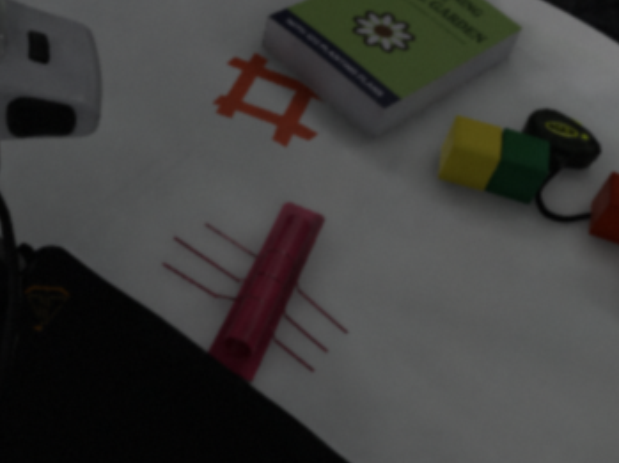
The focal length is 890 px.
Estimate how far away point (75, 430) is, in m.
0.68
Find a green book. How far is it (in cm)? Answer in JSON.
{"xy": [371, 75], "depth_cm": 94.6}
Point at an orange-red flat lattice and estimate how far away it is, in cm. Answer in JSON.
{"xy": [238, 93], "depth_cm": 95.8}
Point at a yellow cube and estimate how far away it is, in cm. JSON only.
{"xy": [469, 158], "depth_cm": 90.2}
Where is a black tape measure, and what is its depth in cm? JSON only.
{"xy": [570, 155], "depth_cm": 95.9}
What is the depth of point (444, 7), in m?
1.05
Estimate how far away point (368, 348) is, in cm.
78.0
